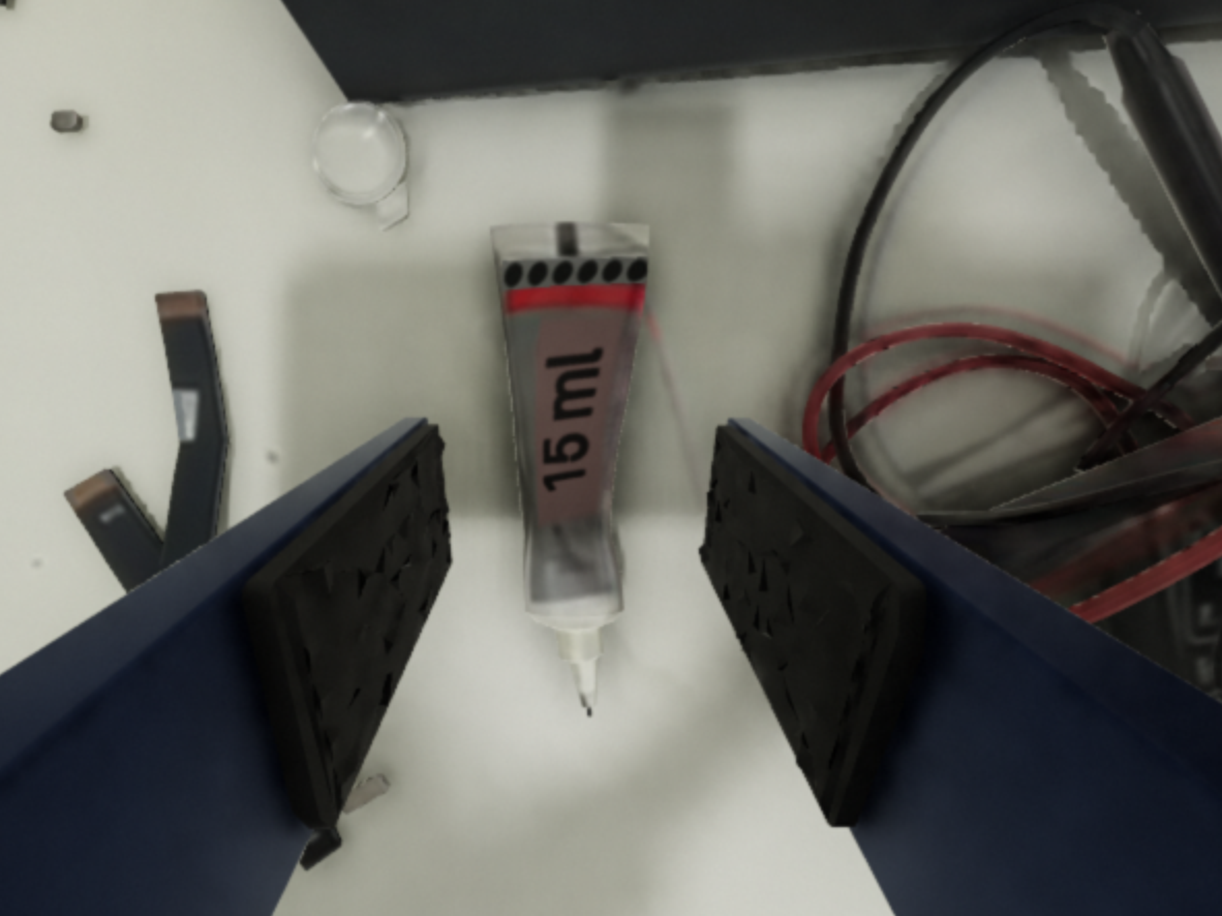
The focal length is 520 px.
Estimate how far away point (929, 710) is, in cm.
3.6
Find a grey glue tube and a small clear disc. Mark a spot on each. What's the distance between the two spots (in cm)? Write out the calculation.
Grey glue tube: at (555, 352), depth ≈ 10.5 cm
Small clear disc: at (379, 162), depth ≈ 11.0 cm
Offset in the image plane ≈ 5.6 cm
Depth offset = 11.0 − 10.5 = 0.5 cm
Total distance = √(offset in the image plane² + depth offset²) = √(5.6² + 0.5²) = 5.6 cm
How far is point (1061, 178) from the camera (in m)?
0.113
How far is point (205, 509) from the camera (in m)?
0.112
